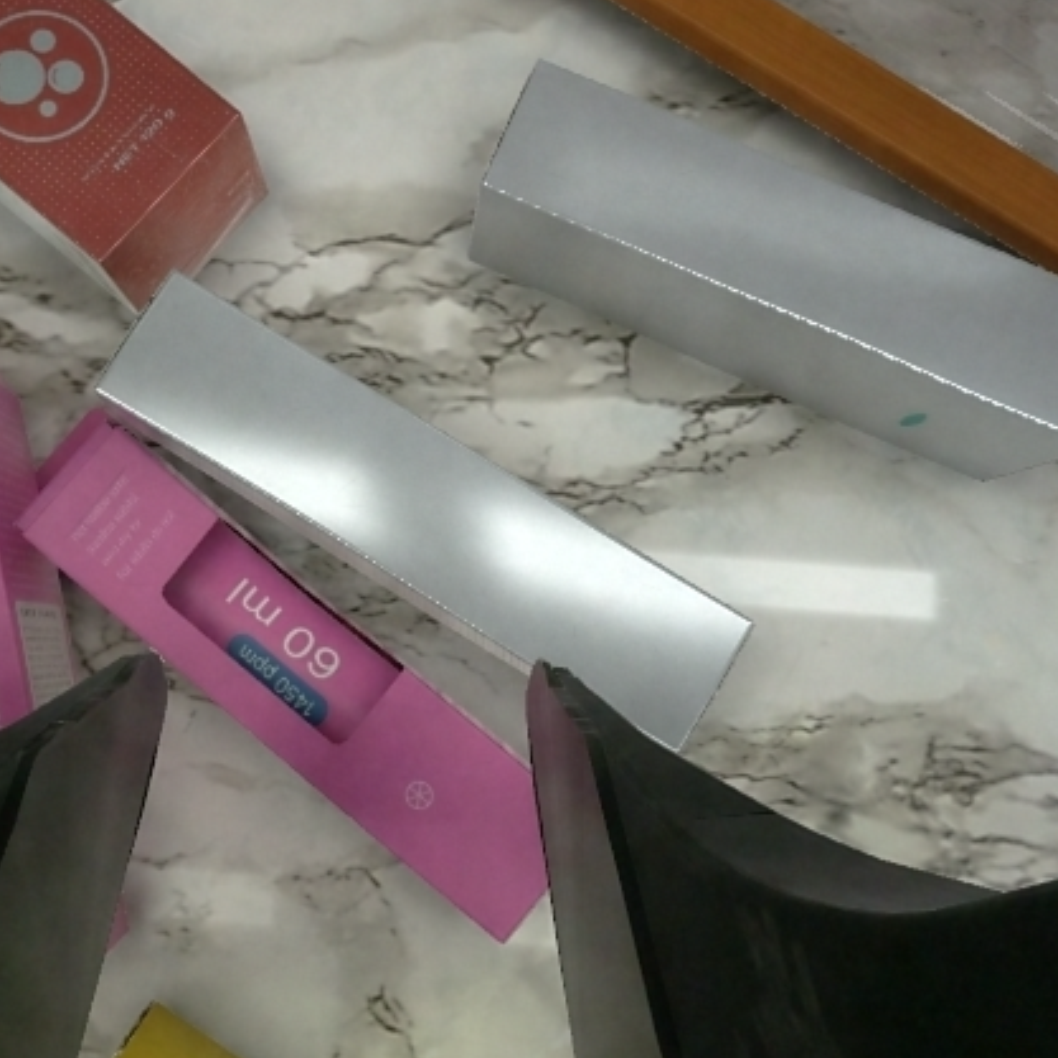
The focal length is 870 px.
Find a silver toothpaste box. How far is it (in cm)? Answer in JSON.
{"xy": [901, 305], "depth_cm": 21.7}
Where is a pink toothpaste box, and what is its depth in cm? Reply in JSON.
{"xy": [135, 521], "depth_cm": 22.0}
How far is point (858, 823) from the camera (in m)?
0.247
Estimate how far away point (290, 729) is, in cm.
21.5
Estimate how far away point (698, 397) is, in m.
0.259
